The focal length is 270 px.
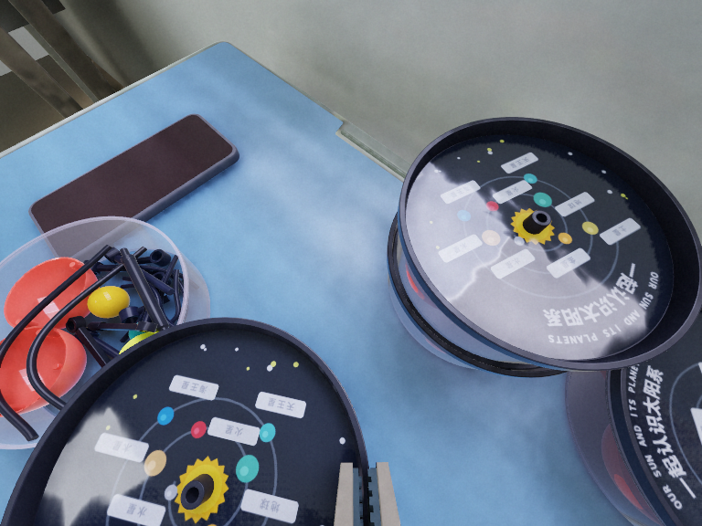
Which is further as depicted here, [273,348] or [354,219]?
[354,219]

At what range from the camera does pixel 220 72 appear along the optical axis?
0.29 meters

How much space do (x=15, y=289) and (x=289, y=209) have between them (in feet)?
0.58

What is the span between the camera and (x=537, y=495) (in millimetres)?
145

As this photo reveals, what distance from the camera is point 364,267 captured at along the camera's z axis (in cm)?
20.0

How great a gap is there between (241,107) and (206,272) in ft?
0.59

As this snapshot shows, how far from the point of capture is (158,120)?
26.5 cm

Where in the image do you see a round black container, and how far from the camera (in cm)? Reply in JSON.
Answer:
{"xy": [589, 431], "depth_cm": 14.1}

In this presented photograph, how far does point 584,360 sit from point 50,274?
302 millimetres

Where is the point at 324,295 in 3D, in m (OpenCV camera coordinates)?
(-0.018, 0.023, 0.191)

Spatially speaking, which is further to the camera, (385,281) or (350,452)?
(385,281)

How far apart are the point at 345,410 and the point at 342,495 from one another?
31 mm

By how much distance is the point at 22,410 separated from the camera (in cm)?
13.8

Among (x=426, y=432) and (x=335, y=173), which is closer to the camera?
(x=426, y=432)

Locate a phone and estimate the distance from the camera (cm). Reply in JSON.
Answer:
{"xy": [151, 191], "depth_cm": 21.8}

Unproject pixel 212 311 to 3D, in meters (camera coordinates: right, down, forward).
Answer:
(-0.096, 0.034, 0.187)

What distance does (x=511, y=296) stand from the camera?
114 mm

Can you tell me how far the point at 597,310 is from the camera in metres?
0.11

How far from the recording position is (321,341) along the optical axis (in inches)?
7.02
